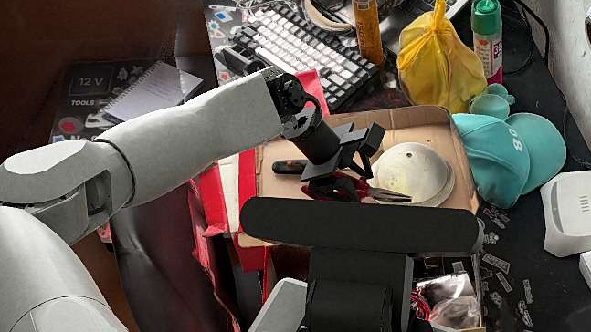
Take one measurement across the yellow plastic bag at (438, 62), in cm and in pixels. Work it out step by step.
True size ≈ 14.5 cm
Endpoints: (400, 86), (467, 46)
Size in pixels = √((467 − 400)² + (86 − 46)²) = 78 px
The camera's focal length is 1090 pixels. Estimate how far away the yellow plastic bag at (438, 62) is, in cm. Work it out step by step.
Distance from the camera = focal length × true size / size in pixels = 1090 × 14.5 / 78 = 202.6 cm
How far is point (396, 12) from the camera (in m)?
2.165
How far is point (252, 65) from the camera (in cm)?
215.5
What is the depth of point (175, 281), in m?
1.700
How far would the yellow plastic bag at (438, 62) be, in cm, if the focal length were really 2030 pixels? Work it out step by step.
Distance from the camera = focal length × true size / size in pixels = 2030 × 14.5 / 78 = 377.4 cm
